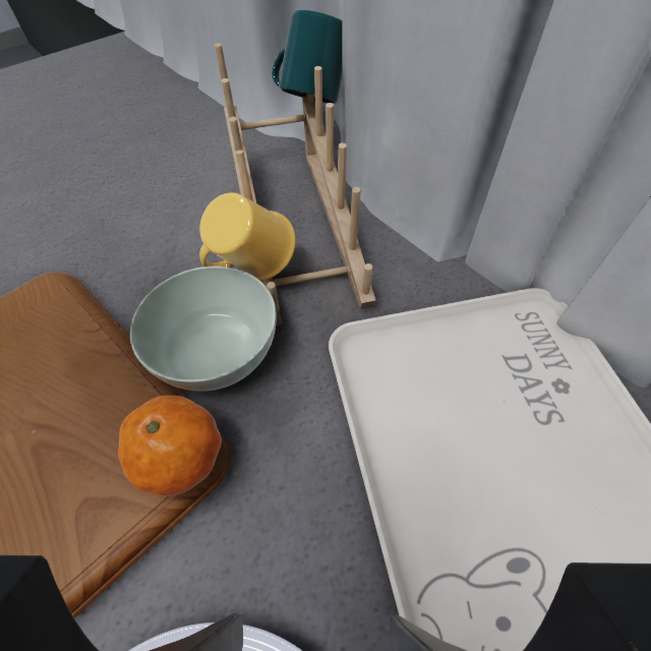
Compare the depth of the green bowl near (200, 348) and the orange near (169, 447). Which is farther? Of the green bowl near (200, 348) and the orange near (169, 447), the one with the larger depth is the green bowl.
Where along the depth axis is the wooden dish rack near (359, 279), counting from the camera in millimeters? The z-distance from the camera to the wooden dish rack near (359, 279) is 494 mm.
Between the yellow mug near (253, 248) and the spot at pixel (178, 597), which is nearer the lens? Between the spot at pixel (178, 597) and the yellow mug near (253, 248), the one closer to the camera is the spot at pixel (178, 597).
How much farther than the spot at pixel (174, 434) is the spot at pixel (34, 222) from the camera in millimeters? From the viewpoint, the spot at pixel (34, 222) is farther than the spot at pixel (174, 434) by approximately 281 mm.
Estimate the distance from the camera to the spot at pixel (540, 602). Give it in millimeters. Relative to the camera, the spot at pixel (540, 602) sits at a depth of 325 mm.
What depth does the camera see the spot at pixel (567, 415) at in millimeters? The distance from the camera to the spot at pixel (567, 415) is 410 mm.
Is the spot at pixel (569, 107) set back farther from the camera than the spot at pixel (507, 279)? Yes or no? No
